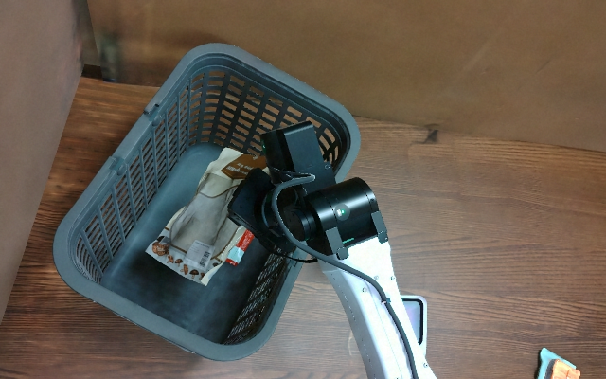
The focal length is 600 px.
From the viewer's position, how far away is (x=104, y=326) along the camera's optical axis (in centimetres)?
98.0

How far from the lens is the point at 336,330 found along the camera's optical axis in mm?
1080

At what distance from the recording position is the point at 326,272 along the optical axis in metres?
0.62

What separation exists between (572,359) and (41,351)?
0.98 meters

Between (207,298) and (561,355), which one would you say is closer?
(207,298)

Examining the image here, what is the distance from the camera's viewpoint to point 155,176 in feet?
3.26

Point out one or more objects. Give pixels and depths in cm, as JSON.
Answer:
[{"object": "grey plastic basket", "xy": [130, 295], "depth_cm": 98.4}]

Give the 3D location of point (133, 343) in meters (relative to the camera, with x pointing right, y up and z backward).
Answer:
(-0.279, -0.253, -0.981)

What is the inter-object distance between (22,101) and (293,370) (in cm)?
60.6

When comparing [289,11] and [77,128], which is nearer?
[289,11]

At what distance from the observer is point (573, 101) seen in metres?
1.23

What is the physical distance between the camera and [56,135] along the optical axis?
41.34 inches

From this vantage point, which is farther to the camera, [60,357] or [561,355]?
[561,355]

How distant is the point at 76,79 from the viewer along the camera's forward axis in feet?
3.66

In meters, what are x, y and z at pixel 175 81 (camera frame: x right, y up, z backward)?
(-0.188, 0.160, -0.879)

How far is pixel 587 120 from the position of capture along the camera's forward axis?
130.2cm

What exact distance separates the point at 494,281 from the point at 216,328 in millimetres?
575

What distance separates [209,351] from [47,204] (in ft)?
1.57
